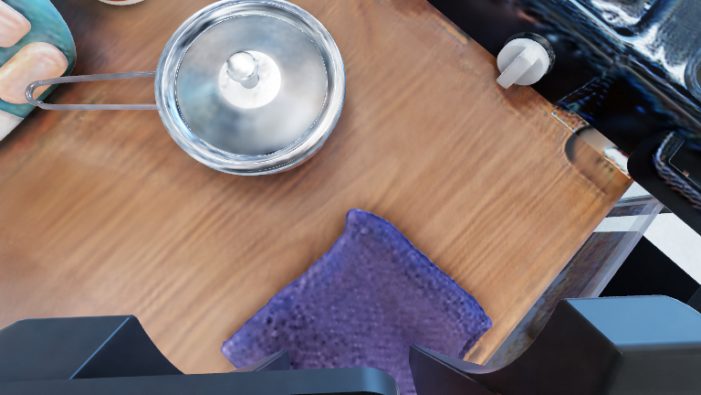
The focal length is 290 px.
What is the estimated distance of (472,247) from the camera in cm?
17.5

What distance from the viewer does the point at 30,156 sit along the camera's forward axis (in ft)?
0.58

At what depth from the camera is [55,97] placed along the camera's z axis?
18.2 centimetres

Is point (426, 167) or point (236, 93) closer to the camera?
point (236, 93)

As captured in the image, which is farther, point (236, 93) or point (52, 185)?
point (52, 185)

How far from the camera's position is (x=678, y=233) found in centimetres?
88.0

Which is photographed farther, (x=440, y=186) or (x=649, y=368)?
(x=440, y=186)

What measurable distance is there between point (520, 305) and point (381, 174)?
11.3 cm

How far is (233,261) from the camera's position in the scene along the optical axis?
0.17 metres

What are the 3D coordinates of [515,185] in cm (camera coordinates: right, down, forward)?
(10.2, -0.8, 18.1)

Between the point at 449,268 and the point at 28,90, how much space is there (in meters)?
0.25

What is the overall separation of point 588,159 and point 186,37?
0.25 meters

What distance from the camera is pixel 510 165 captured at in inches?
7.18

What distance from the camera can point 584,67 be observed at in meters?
0.15

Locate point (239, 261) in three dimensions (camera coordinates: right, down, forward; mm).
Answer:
(-65, 37, 172)

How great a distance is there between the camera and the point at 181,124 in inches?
5.95

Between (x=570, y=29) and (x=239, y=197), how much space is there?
200mm
